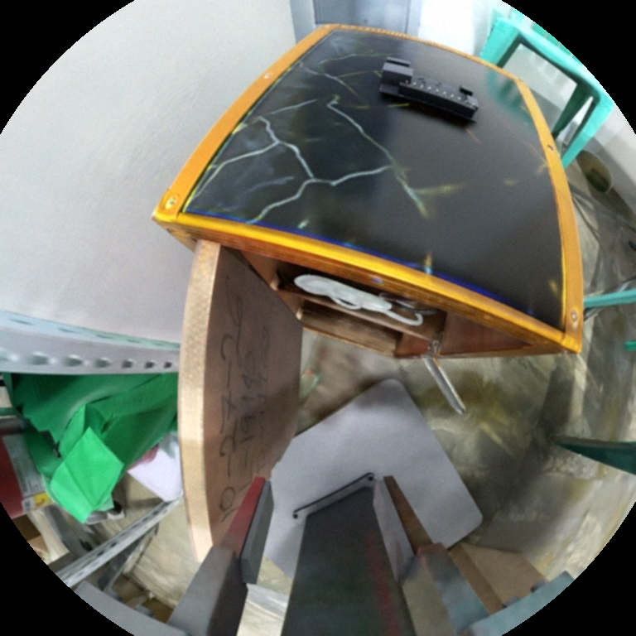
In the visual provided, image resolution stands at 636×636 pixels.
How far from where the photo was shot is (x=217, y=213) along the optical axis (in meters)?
0.107

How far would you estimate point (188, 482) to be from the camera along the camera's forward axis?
0.105 m

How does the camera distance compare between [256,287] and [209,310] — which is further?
[256,287]

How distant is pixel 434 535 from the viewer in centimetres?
39.0

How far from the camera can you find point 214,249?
12.4 centimetres

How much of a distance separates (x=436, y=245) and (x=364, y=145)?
0.065 m

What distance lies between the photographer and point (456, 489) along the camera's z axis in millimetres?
408

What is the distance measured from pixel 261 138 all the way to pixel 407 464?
547 millimetres

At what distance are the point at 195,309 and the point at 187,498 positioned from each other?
0.351 ft

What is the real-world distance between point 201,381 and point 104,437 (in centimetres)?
24.0

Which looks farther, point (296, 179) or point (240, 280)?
point (240, 280)

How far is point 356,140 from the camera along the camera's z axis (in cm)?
11.0

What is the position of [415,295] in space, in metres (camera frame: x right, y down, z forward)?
(0.042, -0.010, 0.105)

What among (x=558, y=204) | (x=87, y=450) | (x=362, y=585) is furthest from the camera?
(x=362, y=585)

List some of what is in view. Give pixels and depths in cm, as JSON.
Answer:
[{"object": "metal shelf rack", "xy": [55, 344], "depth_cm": 12.5}, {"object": "green chair", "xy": [563, 440], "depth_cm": 36.2}, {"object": "black electronic component", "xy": [443, 98], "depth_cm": 10.3}]

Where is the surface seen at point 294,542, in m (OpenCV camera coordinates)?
(-0.053, 0.507, 0.410)

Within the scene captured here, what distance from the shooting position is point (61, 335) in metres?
0.132

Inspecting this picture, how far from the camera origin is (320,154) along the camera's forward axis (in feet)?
0.358
